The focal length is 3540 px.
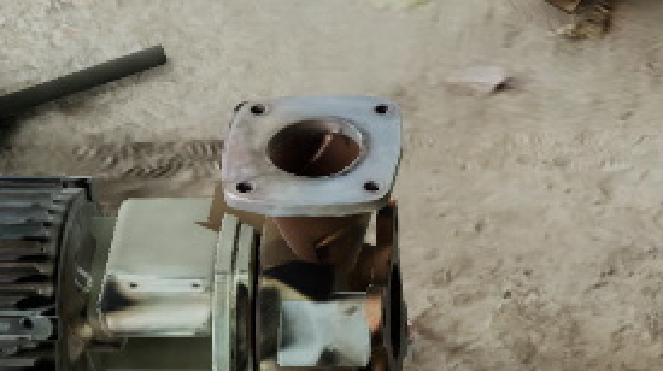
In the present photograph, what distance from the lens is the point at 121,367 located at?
122.51 inches

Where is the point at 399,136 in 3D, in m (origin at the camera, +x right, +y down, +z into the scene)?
(0.056, -0.041, 2.960)

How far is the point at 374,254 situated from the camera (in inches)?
119.93

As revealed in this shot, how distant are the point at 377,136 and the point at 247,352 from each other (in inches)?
8.51

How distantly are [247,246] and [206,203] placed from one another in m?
0.089

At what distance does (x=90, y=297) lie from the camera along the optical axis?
3040 mm

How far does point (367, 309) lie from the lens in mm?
2969

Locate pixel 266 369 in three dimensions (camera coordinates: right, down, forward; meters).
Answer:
(-0.055, 0.156, 2.990)

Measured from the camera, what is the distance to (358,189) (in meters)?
2.911

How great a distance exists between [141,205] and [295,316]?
208 mm

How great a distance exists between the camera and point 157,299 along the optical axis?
3004mm

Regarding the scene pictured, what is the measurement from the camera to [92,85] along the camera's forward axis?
141.89 inches

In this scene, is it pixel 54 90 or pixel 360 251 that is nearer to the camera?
pixel 360 251

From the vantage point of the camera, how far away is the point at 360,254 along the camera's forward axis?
3.044 meters

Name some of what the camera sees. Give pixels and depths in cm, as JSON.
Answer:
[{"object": "dark rod", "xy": [131, 68], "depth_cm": 361.2}]

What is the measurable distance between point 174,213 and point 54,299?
0.487ft
